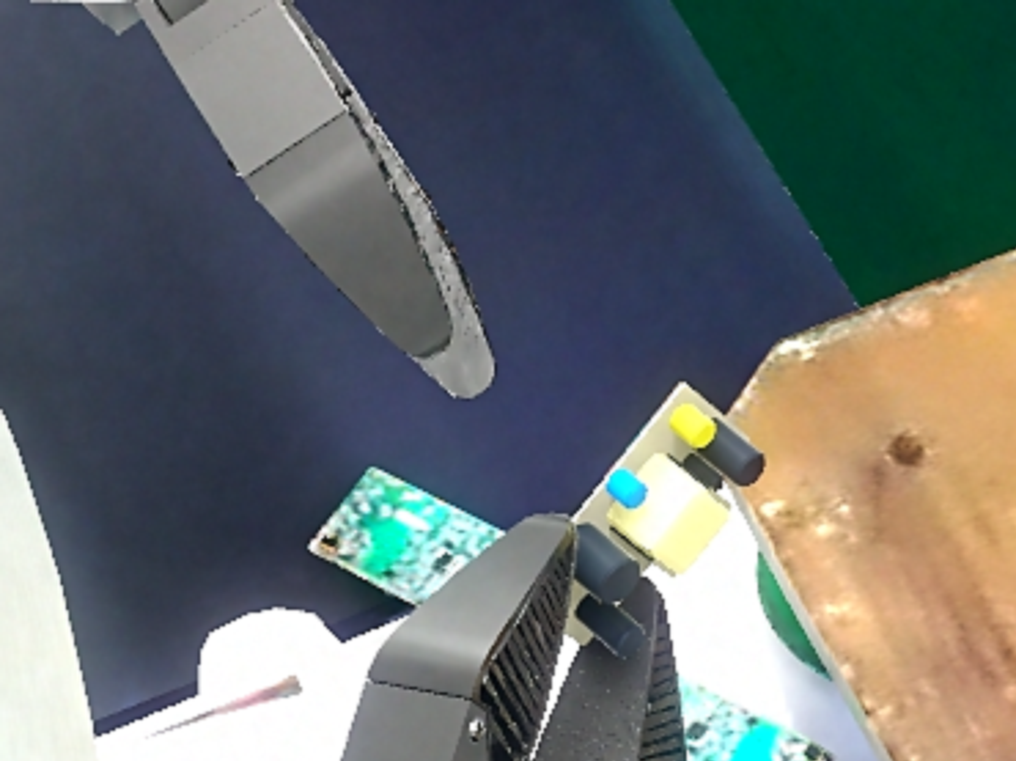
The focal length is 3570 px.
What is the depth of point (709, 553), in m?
1.044
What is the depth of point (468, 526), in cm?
102.7
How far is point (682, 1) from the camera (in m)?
1.180
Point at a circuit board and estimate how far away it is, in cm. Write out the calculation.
Location: (660, 526)
Opposite edges: (568, 636), (724, 414)
Size in pixels = sqrt((724 - 568)^2 + (636 - 414)^2) = 271 px
Actual size: about 5.9 cm
Distance from the camera = focal length * actual size / size in pixels = 3570 * 5.9 / 271 = 77.7 cm
